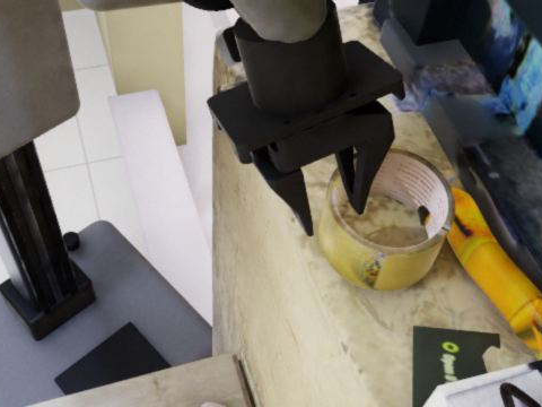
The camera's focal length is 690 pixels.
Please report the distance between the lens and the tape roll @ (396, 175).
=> 20 in
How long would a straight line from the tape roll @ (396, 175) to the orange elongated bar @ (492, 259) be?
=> 4 in
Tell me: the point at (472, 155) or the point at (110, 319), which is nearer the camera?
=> the point at (472, 155)
